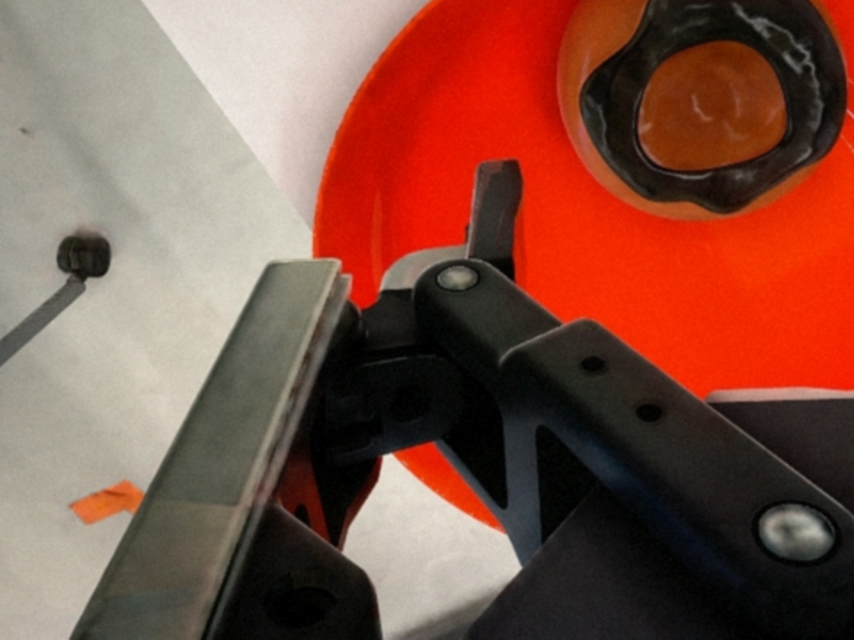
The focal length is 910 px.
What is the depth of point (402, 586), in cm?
148.6
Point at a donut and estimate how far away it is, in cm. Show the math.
Pixel: (719, 29)
Opposite edges: (564, 123), (837, 32)
Span in pixels = sqrt((837 - 564)^2 + (123 - 32)^2) = 288 px
Real span ≈ 5.7 cm
Distance from the camera = focal length * real span / span in pixels = 910 * 5.7 / 288 = 18.0 cm
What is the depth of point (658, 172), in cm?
18.9
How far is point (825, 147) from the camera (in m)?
0.19
